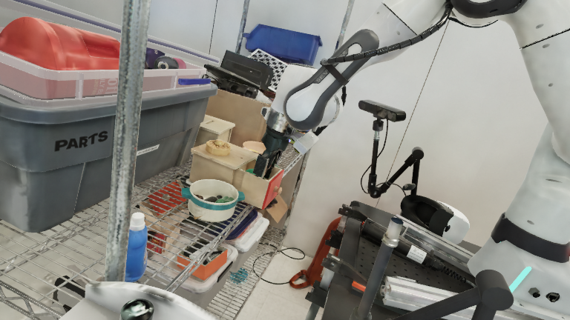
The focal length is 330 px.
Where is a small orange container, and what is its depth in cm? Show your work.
Position in the image: (202, 271)
Opposite edges: (199, 278), (227, 248)
Size in the image = sqrt((227 - 199)^2 + (278 - 248)^2) = 41 px
Physical size ≈ 14.7 cm
Distance = focal length * physical size / size in the image = 330 * 14.7 / 41 = 118.3 cm
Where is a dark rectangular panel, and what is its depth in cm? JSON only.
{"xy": [234, 72], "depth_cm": 138.4}
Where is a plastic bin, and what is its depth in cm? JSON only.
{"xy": [104, 98], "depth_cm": 62.0}
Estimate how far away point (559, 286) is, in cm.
61.8
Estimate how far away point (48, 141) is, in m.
0.555
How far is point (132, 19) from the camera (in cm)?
32.1
